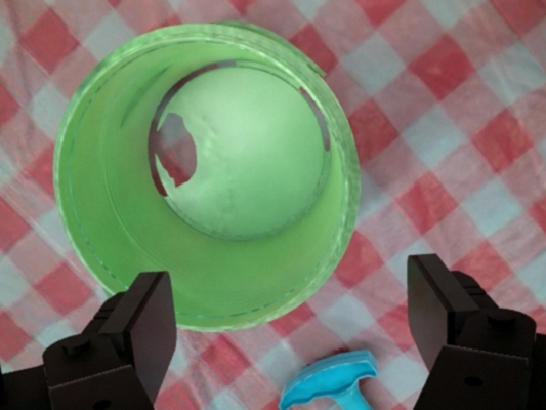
> Can you estimate how far the light green bucket seen at (224,277) is from the toy water gun seen at (328,371)? Use cm. Roughly is fine.
11
> What distance separates the spot at pixel (345,153) from the camera? Use cm. Roughly is fine.
26
> Estimate the distance from the camera to the spot at pixel (151,288). Use cm. Roughly is fine.
14
